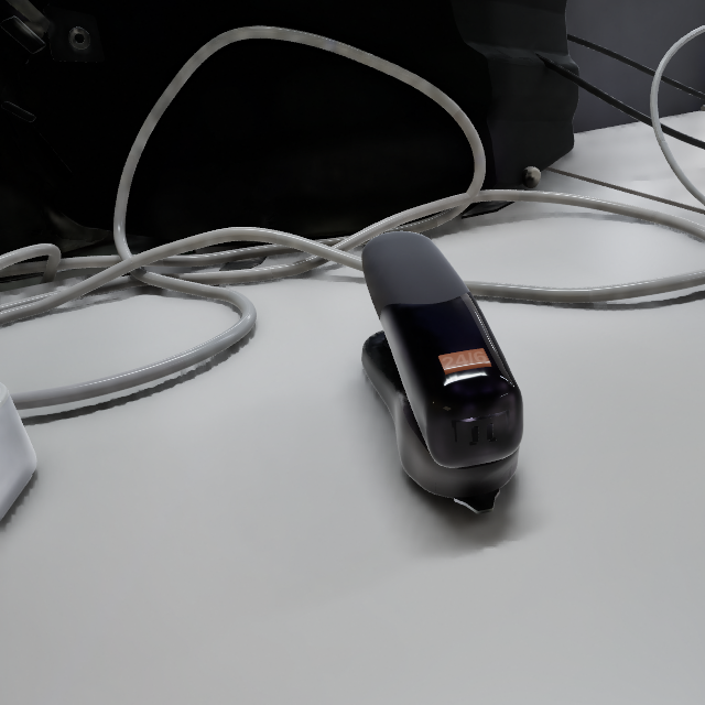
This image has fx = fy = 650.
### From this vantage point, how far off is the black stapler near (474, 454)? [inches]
7.7 inches

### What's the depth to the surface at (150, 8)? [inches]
18.7 inches

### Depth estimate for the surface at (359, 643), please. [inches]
6.7 inches

